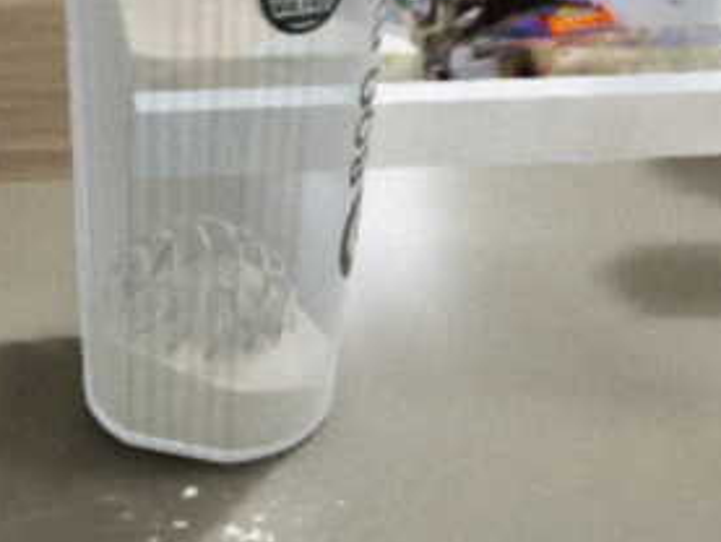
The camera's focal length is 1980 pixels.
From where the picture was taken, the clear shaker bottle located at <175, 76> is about 46.8 centimeters away.
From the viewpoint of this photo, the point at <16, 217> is 63.6 centimeters away.
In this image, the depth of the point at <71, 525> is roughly 50.5 centimeters.
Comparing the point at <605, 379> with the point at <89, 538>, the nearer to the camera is the point at <89, 538>.
